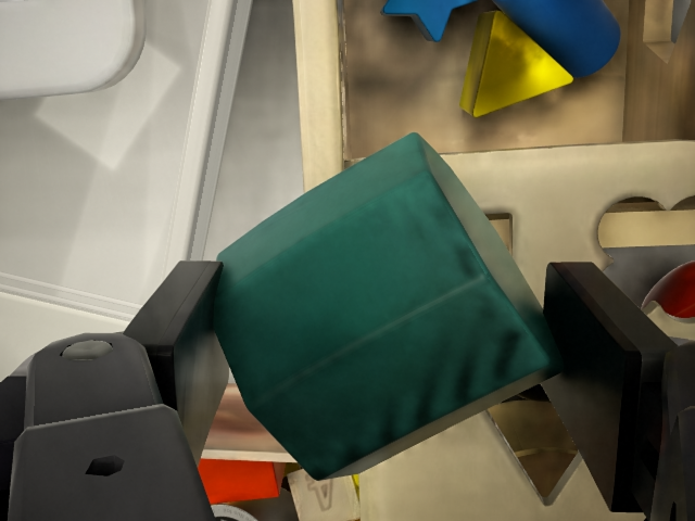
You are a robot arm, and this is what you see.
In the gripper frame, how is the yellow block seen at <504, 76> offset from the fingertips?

Right 0.053m, up 0.033m and forward 0.164m

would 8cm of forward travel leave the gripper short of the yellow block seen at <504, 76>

Yes

